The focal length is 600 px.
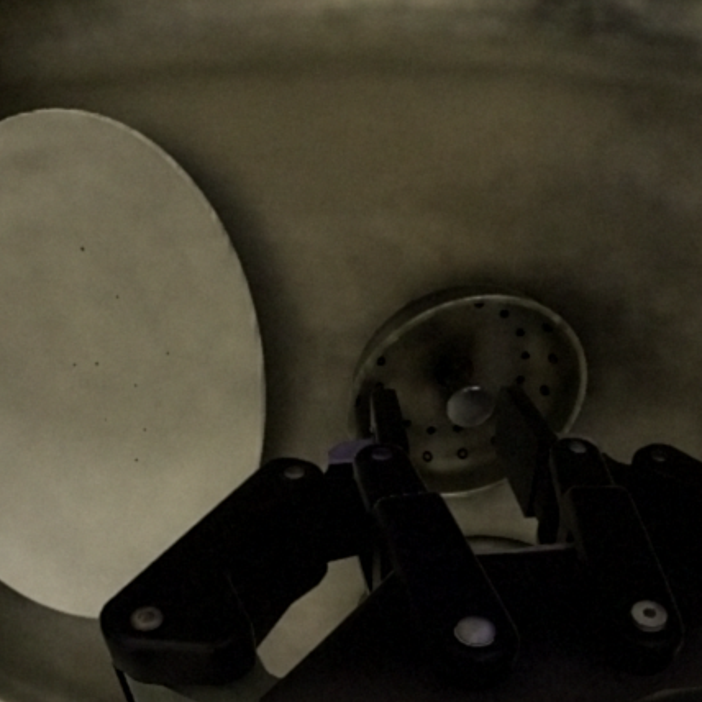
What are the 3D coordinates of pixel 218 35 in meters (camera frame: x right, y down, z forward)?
(-0.054, -0.130, 0.219)

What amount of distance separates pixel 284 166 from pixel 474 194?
0.07 meters

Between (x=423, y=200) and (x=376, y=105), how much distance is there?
0.133 feet

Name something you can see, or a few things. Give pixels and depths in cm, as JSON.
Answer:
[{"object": "white plate", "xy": [48, 425], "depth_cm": 26.3}]

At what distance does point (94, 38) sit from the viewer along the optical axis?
0.23 m

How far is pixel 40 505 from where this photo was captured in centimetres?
26.6

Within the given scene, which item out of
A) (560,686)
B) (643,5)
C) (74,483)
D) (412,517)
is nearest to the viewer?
(560,686)

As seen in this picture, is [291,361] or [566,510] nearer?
[566,510]

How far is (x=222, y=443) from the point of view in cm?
22.7

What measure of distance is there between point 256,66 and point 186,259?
8.3cm

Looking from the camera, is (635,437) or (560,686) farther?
(635,437)

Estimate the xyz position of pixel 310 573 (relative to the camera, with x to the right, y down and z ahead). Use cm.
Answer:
(-0.9, 4.8, 12.2)

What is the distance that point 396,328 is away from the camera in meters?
0.17

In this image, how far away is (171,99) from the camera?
23.0 centimetres

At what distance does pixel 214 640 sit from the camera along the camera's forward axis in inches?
2.95

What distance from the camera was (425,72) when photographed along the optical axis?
20.4 centimetres

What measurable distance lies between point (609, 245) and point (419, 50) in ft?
0.33

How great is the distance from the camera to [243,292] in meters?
0.21
